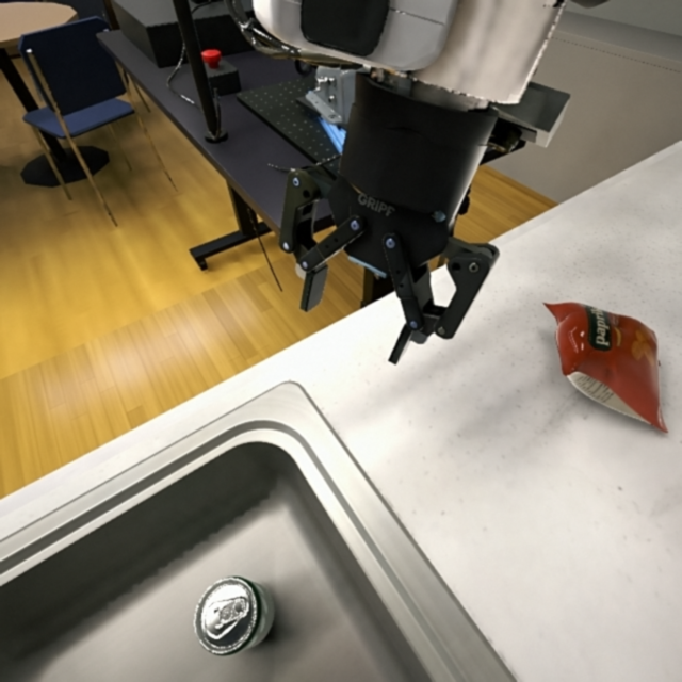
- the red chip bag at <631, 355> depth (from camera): 38.7 centimeters
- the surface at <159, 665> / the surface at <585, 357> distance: 53.6 centimeters
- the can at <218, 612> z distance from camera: 32.5 centimeters
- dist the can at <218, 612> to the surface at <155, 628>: 13.9 centimeters
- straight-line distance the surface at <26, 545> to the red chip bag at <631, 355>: 61.1 centimeters
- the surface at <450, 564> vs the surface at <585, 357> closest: The surface at <450, 564>
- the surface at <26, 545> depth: 33.5 centimeters
